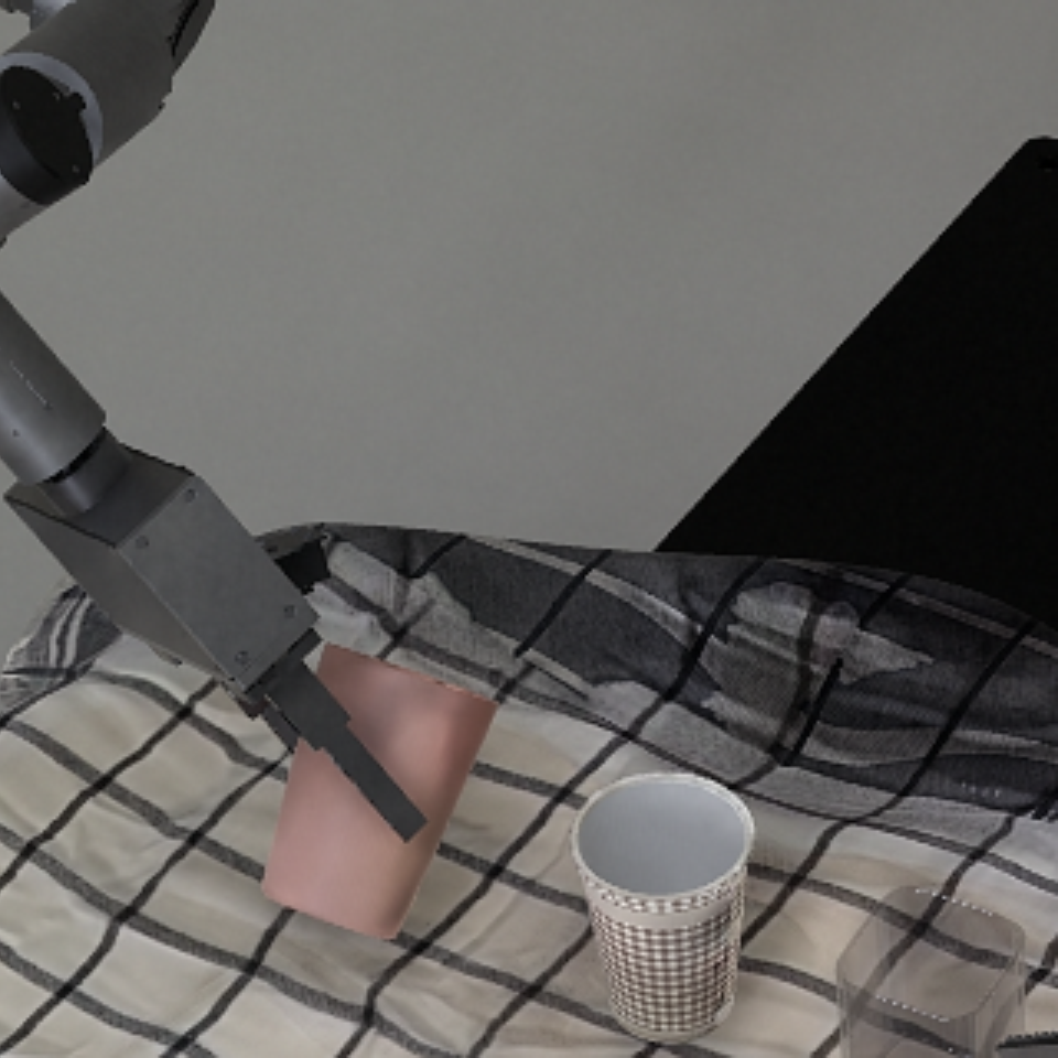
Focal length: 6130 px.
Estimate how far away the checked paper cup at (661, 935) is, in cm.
247.0
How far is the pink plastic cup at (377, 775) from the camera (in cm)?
247.1
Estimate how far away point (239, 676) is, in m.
2.375
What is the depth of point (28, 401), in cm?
239.4
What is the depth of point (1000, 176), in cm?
312.4
